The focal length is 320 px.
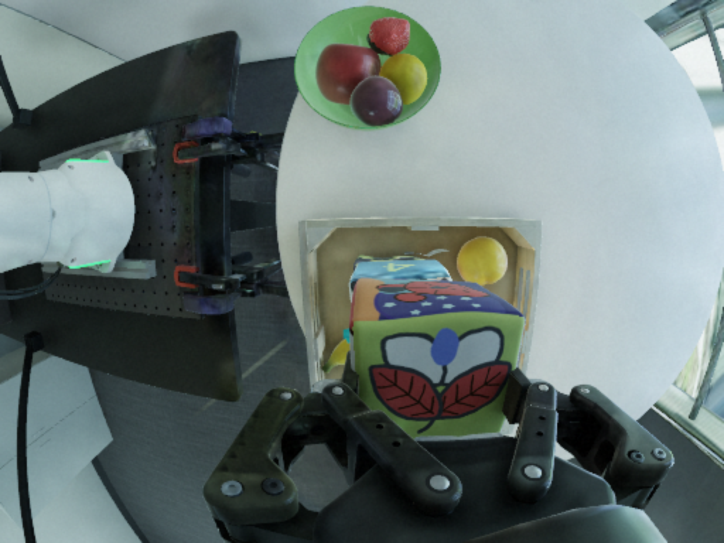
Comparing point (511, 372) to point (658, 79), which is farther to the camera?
point (658, 79)

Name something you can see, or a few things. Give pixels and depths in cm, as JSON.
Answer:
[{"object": "dark purple plum", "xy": [368, 103], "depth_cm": 27.3}, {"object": "large yellow orange fruit", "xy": [492, 258], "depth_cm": 33.0}, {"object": "red strawberry", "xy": [392, 38], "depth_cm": 26.7}]

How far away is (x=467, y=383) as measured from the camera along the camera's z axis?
131 millimetres

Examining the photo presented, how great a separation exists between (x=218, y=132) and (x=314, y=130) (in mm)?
124

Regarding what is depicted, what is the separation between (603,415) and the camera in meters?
0.09

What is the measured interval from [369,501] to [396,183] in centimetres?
36.0

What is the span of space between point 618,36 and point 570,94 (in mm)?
209

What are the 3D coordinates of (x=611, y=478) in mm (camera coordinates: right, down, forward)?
(80, 66, 63)

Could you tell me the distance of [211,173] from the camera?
0.40 meters

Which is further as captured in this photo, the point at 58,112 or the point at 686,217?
the point at 58,112

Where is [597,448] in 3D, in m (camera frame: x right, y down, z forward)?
(0.089, 0.067, 0.083)

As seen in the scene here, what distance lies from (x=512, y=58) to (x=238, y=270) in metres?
0.51

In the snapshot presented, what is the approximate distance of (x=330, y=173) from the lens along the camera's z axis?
0.38 m

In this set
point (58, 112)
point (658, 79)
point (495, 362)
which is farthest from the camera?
point (58, 112)

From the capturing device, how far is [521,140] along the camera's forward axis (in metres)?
0.36

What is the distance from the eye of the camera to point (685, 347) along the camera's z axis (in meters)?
0.40

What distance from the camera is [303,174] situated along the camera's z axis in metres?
0.38

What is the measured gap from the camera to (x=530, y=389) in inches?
4.31
